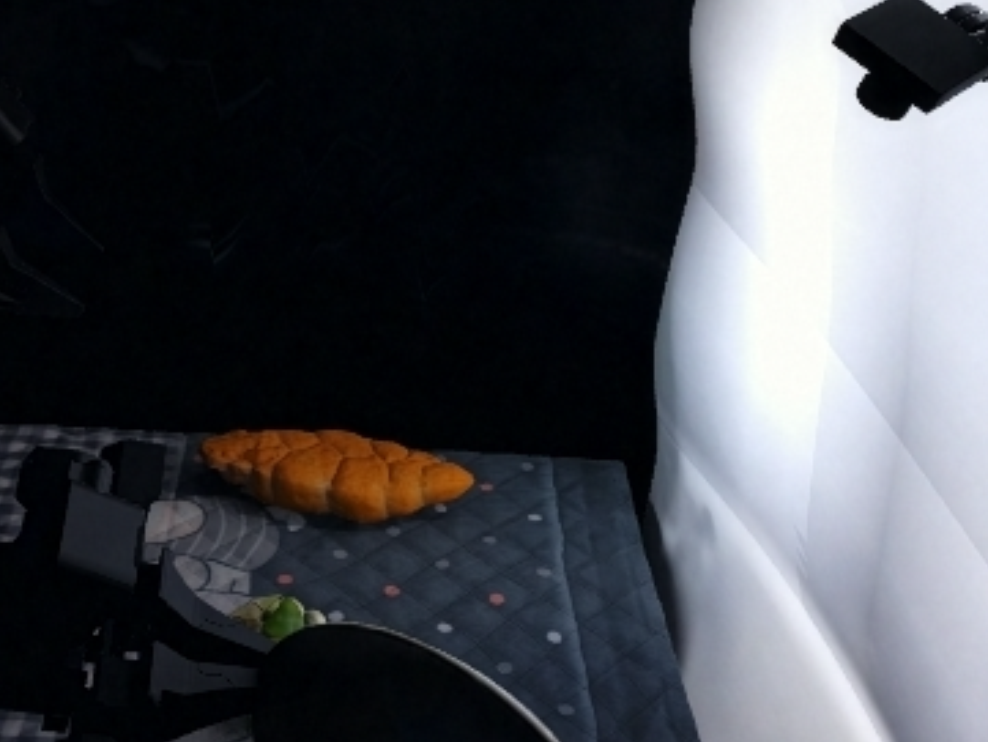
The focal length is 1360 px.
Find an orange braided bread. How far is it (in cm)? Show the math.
Pixel: (373, 496)
Edge pixels: (197, 451), (462, 494)
Span in pixels = √((462 - 197)² + (494 - 451)²) = 268 px
Physical span ≈ 18.3 cm
Depth = focal length × physical span / span in pixels = 1360 × 18.3 / 268 = 92.9 cm
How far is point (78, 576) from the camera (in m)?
0.485
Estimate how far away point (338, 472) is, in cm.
92.0
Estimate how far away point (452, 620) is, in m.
0.857
